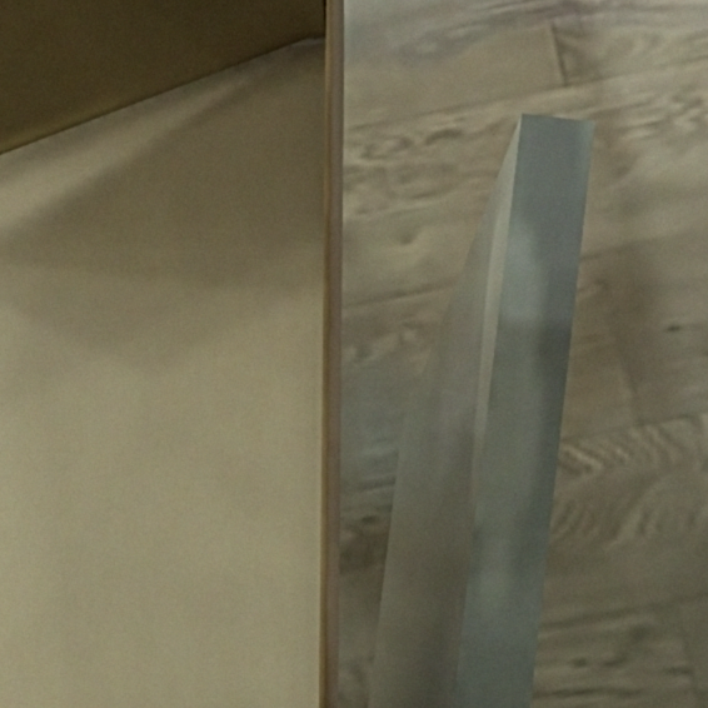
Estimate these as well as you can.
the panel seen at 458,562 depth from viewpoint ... 27.5 cm
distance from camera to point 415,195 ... 107.5 cm
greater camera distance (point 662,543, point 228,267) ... point 662,543
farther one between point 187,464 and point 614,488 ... point 614,488
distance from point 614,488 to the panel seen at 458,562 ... 78.8 cm
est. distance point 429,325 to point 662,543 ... 28.0 cm
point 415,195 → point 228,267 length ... 92.4 cm
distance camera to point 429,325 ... 105.6 cm
